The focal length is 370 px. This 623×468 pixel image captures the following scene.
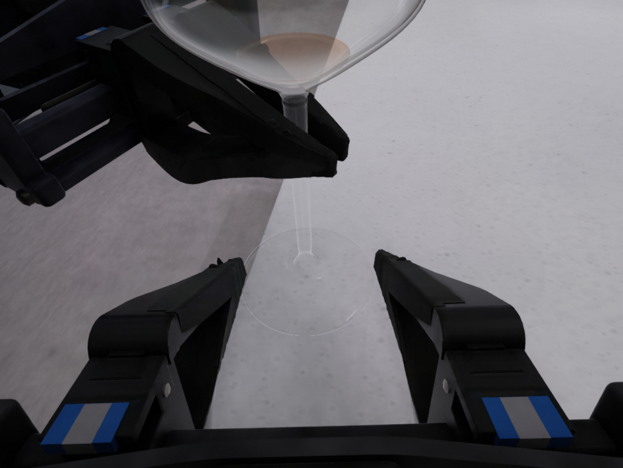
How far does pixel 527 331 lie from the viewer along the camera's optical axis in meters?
0.191

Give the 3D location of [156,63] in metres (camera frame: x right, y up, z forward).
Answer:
(-0.054, 0.060, 0.129)

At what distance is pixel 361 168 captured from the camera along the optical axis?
0.291 metres

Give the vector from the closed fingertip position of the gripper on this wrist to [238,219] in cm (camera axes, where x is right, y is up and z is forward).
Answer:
(-31.1, 7.3, 140.4)

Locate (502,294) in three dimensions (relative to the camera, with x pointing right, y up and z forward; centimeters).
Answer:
(10.7, -3.4, 20.7)

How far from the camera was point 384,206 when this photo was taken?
0.853 ft

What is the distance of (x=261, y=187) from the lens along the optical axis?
1.720m

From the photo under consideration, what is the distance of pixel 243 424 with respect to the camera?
16.5 centimetres

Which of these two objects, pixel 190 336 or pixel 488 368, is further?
pixel 190 336

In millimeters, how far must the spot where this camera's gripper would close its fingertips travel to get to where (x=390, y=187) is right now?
124

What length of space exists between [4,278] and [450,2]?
1.688m

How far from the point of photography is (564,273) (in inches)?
8.48

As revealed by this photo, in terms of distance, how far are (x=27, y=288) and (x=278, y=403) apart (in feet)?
5.189

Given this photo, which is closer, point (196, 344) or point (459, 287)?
point (459, 287)

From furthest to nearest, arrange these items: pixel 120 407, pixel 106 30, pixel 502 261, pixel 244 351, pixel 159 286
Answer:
pixel 159 286 > pixel 502 261 > pixel 244 351 > pixel 106 30 > pixel 120 407

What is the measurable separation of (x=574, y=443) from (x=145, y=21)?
0.674ft

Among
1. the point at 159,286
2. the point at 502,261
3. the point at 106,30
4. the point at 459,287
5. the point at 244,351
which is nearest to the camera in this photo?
the point at 459,287

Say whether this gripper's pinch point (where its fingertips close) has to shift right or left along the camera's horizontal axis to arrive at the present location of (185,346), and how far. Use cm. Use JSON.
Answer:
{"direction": "left", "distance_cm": 4.5}

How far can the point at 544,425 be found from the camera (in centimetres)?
6.8

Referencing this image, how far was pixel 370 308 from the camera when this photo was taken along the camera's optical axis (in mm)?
204

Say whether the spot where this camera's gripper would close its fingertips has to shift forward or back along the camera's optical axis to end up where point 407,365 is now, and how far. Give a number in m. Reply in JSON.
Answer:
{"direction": "back", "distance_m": 0.049}

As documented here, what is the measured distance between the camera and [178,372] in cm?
12.7

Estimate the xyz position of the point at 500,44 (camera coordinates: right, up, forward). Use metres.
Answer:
(0.231, 0.231, 0.453)

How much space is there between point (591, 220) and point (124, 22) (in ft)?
0.955

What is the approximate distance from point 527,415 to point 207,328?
10.6 centimetres

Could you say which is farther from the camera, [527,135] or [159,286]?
[159,286]

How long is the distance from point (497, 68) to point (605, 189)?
0.207 m
